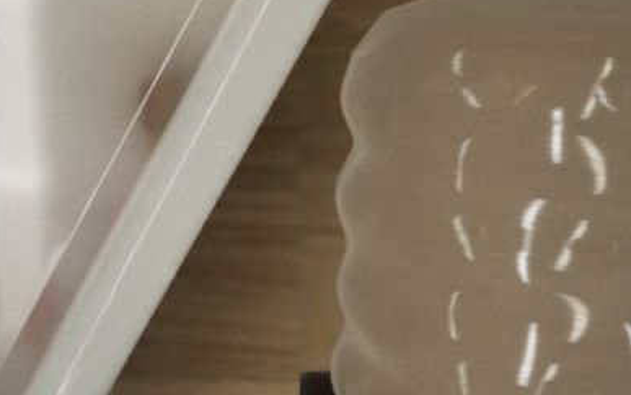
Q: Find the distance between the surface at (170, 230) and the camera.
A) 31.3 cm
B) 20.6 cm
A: B
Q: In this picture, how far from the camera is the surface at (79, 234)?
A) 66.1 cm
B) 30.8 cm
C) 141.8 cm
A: B
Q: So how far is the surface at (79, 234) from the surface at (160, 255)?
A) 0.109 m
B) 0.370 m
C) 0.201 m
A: A
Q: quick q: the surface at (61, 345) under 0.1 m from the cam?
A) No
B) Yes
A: A
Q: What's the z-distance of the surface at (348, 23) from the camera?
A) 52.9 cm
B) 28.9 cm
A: B
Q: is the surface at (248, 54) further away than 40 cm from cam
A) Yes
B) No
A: B
